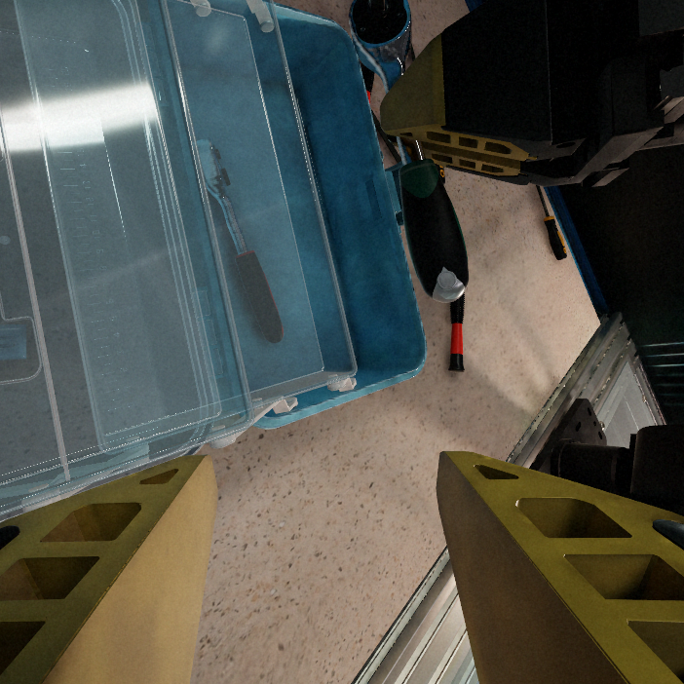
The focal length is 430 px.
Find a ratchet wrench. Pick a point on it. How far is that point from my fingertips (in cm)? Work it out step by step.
Where the fingertips would meet: pixel (325, 476), depth ≈ 9.1 cm
Ratchet wrench: pixel (428, 237), depth ≈ 18.0 cm
Forward = object depth - fingertip depth = 18.0 - 9.1 = 8.9 cm
Right of the fingertips ≈ 4.9 cm
Down from the fingertips ≈ -6.5 cm
Straight-line distance = √(forward² + right² + down²) = √(8.9² + 4.9² + (-6.5)²) = 12.1 cm
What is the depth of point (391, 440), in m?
0.369
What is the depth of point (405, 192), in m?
0.188
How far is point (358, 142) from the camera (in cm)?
33.0
